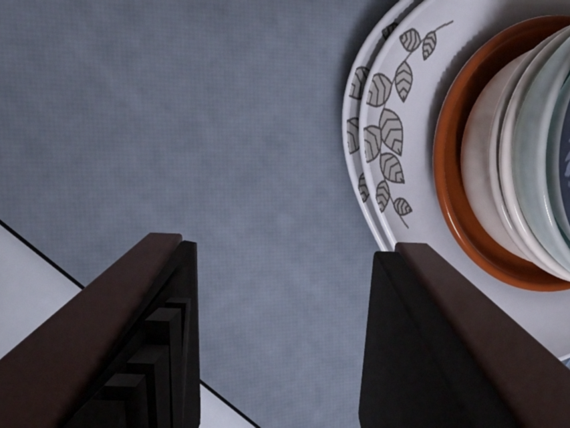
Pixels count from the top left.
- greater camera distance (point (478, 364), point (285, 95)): point (285, 95)
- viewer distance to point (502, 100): 19 cm
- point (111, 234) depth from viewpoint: 23 cm
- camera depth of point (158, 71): 22 cm
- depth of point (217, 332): 24 cm
